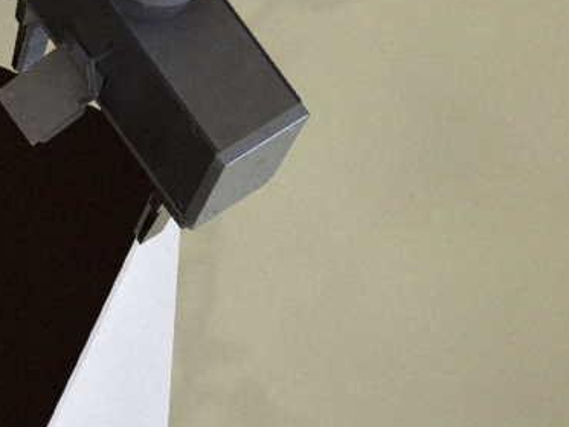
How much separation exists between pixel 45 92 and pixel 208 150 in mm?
99

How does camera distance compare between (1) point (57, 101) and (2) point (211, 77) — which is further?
(1) point (57, 101)

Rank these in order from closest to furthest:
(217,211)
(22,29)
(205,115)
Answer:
(205,115), (217,211), (22,29)

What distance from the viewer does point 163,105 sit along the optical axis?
0.90 m

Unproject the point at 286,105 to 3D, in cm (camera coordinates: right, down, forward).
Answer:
(0.1, -4.2, 89.5)

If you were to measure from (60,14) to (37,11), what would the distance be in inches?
0.94

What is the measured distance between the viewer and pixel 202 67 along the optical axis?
35.15 inches

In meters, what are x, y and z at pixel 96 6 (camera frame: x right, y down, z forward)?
(-0.074, -0.081, 0.902)

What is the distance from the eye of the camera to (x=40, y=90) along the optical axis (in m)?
0.95

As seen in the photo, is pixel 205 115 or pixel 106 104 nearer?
pixel 205 115

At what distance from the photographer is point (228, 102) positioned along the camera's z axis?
0.89m

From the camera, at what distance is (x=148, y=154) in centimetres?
94.3

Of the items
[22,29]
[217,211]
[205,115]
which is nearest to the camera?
[205,115]

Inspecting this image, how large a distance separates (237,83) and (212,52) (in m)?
0.02

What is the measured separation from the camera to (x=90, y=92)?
936 mm

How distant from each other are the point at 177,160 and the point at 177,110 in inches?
1.36

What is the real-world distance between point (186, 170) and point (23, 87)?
0.09 meters

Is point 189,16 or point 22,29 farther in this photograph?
point 22,29

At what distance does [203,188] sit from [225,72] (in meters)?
0.05

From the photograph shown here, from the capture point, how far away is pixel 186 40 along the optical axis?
89.5cm

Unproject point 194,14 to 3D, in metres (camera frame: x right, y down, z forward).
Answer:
(-0.035, -0.078, 0.900)

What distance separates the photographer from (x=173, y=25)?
0.90 meters

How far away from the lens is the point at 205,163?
2.939 ft
